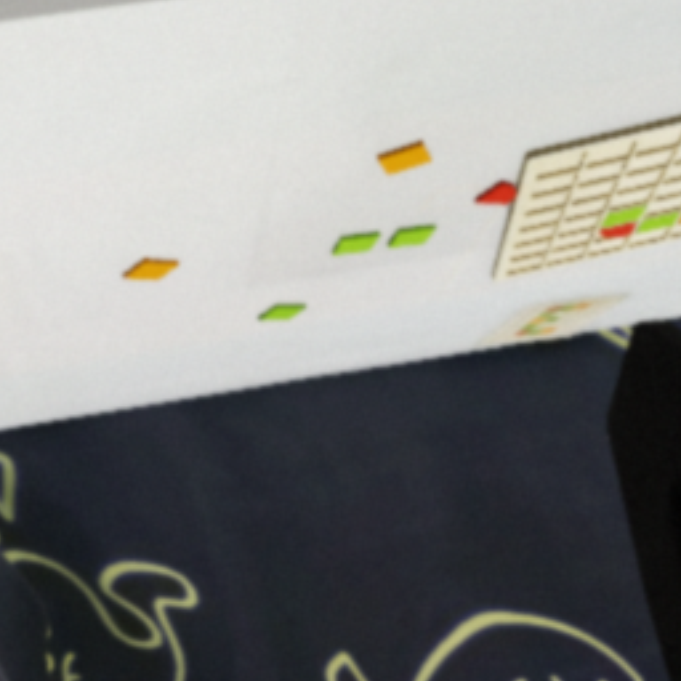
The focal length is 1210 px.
(1) checking depth order, the spot at (661,129) or the pattern card at (541,312) nearer the camera?
Solution: The spot at (661,129).
(2) What distance separates the spot at (674,400) from the camera? A rough figure will do.
Solution: Approx. 0.11m.
(3) Depth to the spot at (650,410), please. A rough figure will do.
Solution: Approx. 0.12m.
(4) How far is the spot at (607,206) from where the picture was taken? A rough figure will do.
Solution: Approx. 0.80m.
(5) Find the distance between the spot at (551,187) and the camera. A rough figure will do.
Solution: Approx. 0.75m.
(6) Give me the direct distance from the spot at (674,400) to the pattern card at (541,312). A rough figure will do.
Solution: Approx. 0.93m.
